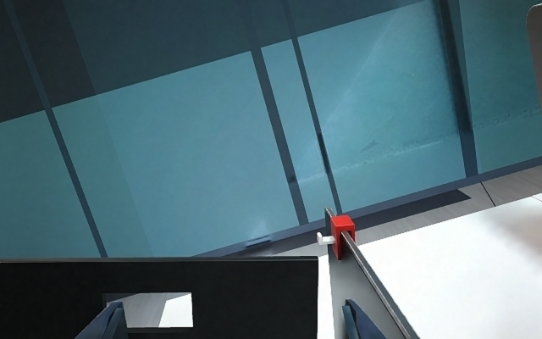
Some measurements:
### Distance to pixel x=397, y=258 exceeds distance to pixel x=202, y=303 by how much? I need it in m. Leave out the unit.
0.714

### Estimate how far from the lens the red hook located at x=337, y=226 is. I need it in m. Leave out the unit.
0.403

### Please tell me the depth of pixel x=488, y=257 as seen from the camera. I need it in m. Leave out the unit.
0.785

### Is the separation between pixel x=411, y=333 and the camera under 0.4 m?
yes

### Tell me how far into the scene pixel x=477, y=259 sits, measured from the camera. I need it in m. Leave out the unit.
0.787

